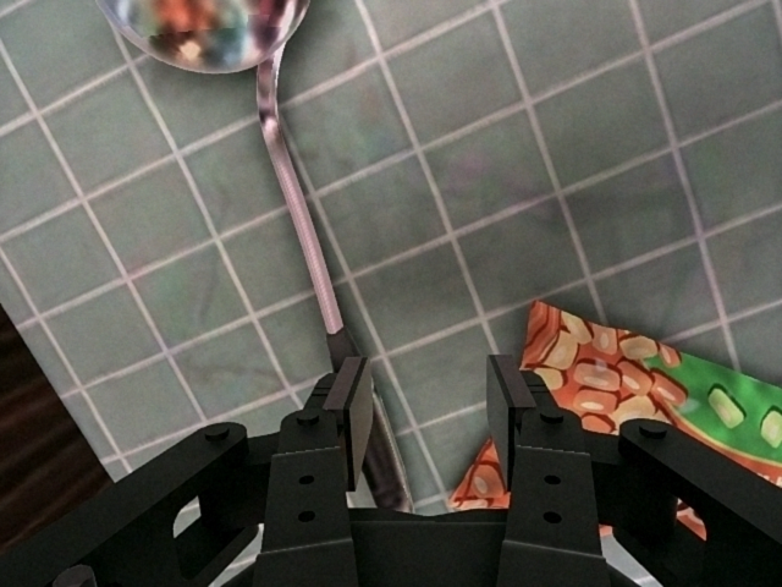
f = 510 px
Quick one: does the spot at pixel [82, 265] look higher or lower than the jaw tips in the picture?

The spot at pixel [82, 265] is higher in the picture.

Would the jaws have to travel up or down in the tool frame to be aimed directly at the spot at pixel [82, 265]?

For pointing at the spot at pixel [82, 265], the required vertical shift in the gripper's own frame is up.

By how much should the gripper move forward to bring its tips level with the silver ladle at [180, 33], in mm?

Roughly 20 millimeters ahead of the tips.

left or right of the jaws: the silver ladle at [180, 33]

That's left.

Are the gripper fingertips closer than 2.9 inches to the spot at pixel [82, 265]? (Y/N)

N

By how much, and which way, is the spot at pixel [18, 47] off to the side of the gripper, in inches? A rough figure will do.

For the spot at pixel [18, 47]: 7 inches to the left.

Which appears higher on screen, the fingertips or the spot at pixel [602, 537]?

The fingertips are higher in the photo.

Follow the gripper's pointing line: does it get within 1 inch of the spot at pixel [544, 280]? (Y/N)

N

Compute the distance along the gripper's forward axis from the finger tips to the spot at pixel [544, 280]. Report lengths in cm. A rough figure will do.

8 centimeters.

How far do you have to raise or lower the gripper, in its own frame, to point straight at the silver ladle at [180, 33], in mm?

For the arm to point straight at the silver ladle at [180, 33], its up/down shift in the gripper frame is 102 millimeters up.

